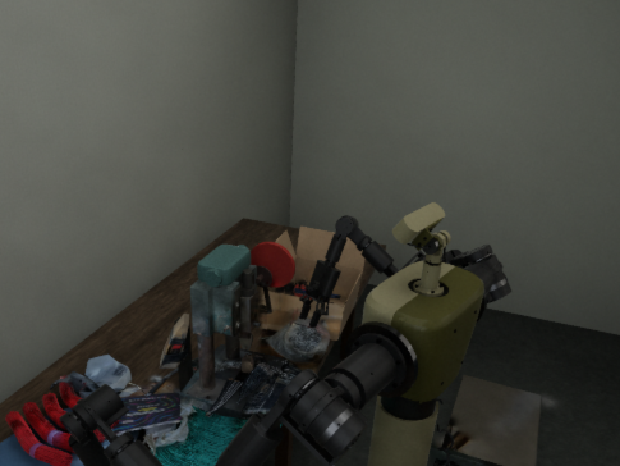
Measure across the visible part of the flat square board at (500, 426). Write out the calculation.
True span ≈ 42.3 cm
Opposite edges: (451, 413), (537, 437)
Span in pixels = √((537 − 451)² + (437 − 413)²) = 89 px
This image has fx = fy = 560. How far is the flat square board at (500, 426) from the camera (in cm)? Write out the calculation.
Depth = focal length × true span / span in pixels = 560 × 42.3 / 89 = 266.2 cm
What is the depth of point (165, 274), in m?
2.46
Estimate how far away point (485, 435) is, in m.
2.66
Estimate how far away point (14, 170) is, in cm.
156.0
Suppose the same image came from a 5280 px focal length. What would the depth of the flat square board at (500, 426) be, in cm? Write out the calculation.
Depth = focal length × true span / span in pixels = 5280 × 42.3 / 89 = 2509.5 cm
